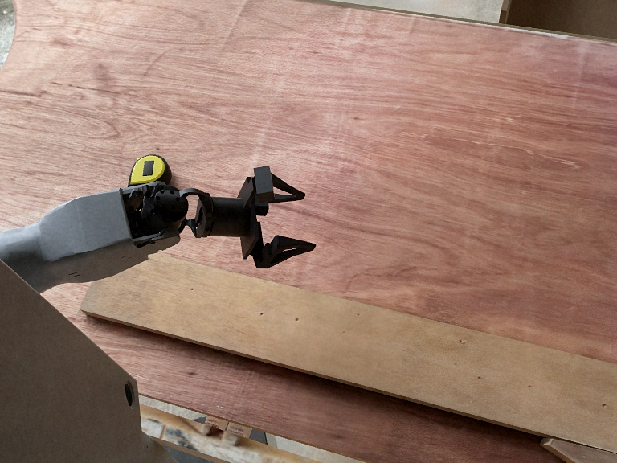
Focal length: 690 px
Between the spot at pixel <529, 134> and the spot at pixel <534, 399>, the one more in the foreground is the spot at pixel <534, 399>.
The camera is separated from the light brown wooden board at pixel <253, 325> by 107.9 cm.
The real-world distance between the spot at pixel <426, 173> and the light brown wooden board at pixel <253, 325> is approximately 39.9 cm.
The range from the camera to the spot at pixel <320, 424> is 101.2 cm.
